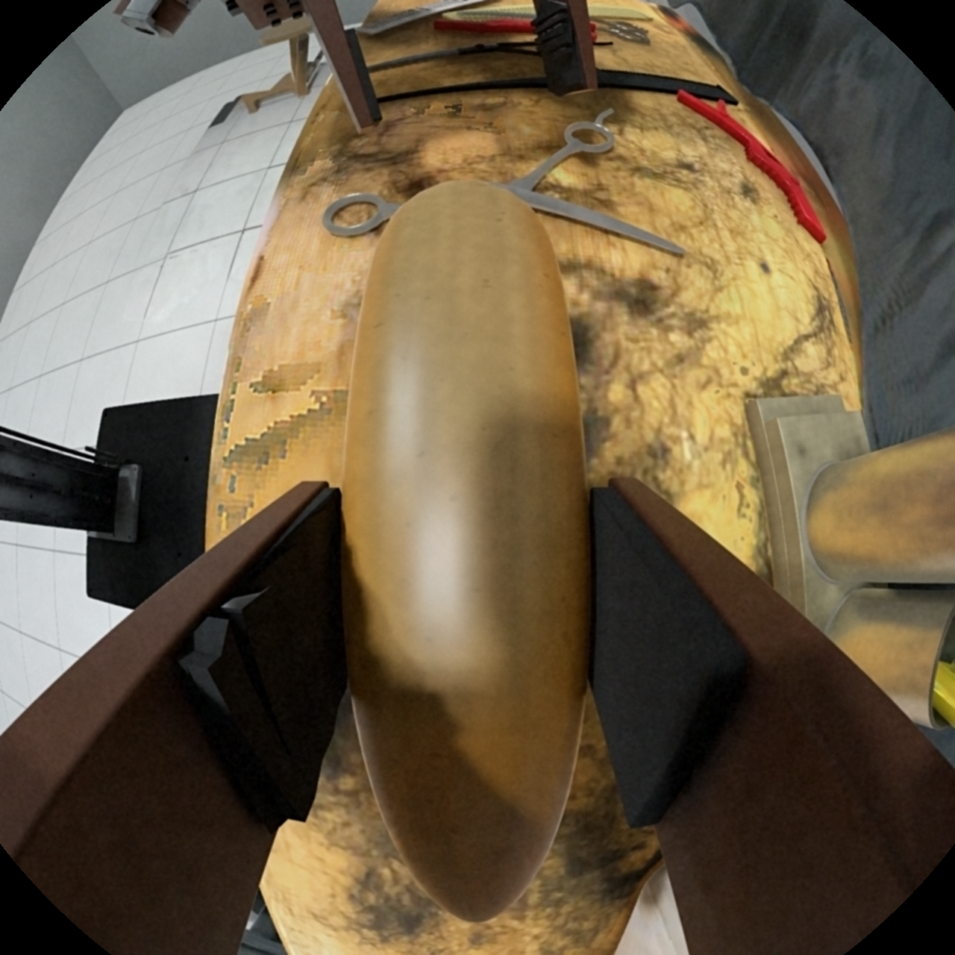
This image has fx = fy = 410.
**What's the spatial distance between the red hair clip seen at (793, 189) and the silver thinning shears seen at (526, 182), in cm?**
15 cm

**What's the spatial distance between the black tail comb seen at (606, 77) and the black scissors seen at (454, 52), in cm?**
9 cm

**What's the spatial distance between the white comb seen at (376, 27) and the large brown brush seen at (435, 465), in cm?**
36 cm

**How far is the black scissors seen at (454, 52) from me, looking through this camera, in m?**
0.16 m

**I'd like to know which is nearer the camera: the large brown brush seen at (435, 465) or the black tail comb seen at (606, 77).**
the large brown brush

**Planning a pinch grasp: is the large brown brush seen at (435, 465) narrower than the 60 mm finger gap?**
yes

